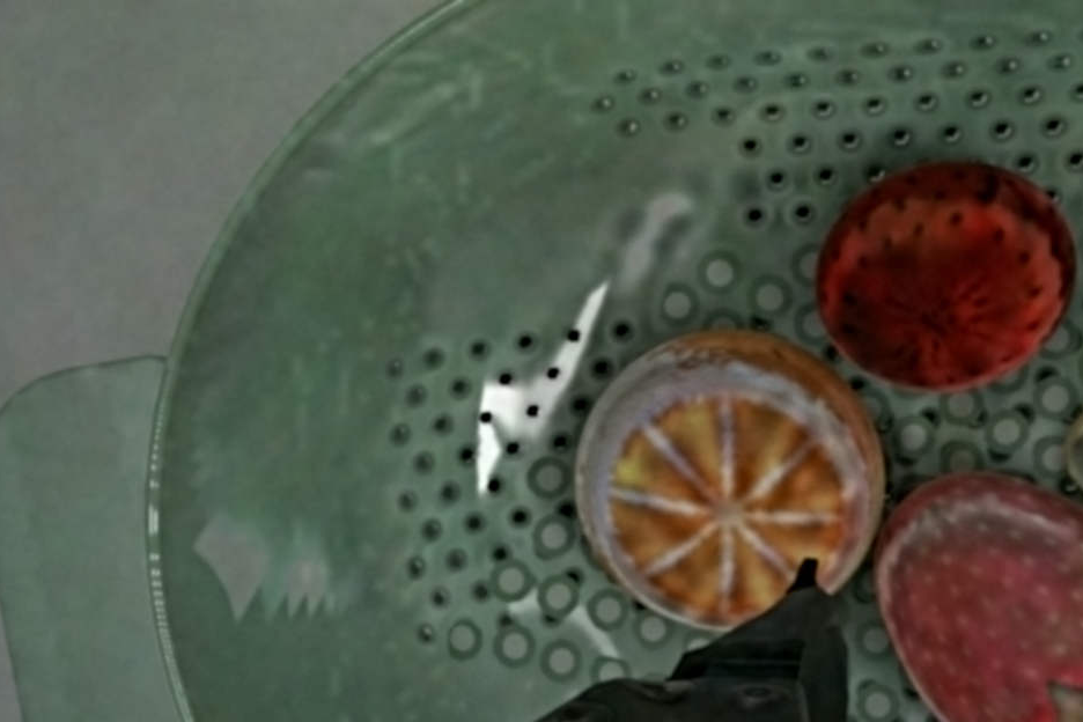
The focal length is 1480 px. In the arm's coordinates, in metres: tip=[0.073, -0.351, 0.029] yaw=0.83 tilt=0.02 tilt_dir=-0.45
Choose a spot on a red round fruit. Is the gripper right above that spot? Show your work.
Red round fruit: pixel (942, 270)
Going straight down, the gripper lands at: (995, 488)
Error right in the image: about -0.013 m
Error up in the image: about 0.041 m
Image right, in the arm's axes = (cos(yaw), sin(yaw)) = (cos(0.83), sin(0.83)) = (0.675, 0.738)
Image up, in the arm's axes = (-sin(yaw), cos(yaw)) = (-0.738, 0.675)
Move = error right * image right + error up * image up = -0.013 * (0.675, 0.738) + 0.041 * (-0.738, 0.675) = (-0.039, 0.018) m
Target = tip + move = (0.073, -0.351) + (-0.039, 0.018) = (0.034, -0.333) m
Length of the move = sqrt((-0.039)^2 + 0.018^2) = 0.043 m
Lined up (within 0.02 m)? 0.043 >= 0.02, so no
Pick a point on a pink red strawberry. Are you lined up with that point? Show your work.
Pink red strawberry: pixel (1001, 630)
Going straight down, the gripper lands at: (995, 488)
Error right in the image: about 0.000 m
Error up in the image: about -0.021 m
Image right, in the arm's axes = (cos(yaw), sin(yaw)) = (cos(0.83), sin(0.83)) = (0.675, 0.738)
Image up, in the arm's axes = (-sin(yaw), cos(yaw)) = (-0.738, 0.675)
Move = error right * image right + error up * image up = 0.000 * (0.675, 0.738) + (-0.021) * (-0.738, 0.675) = (0.015, -0.014) m
Target = tip + move = (0.073, -0.351) + (0.015, -0.014) = (0.088, -0.365) m
Length of the move = sqrt(0.015^2 + (-0.014)^2) = 0.021 m
Lined up (within 0.02 m)? 0.021 >= 0.02, so no
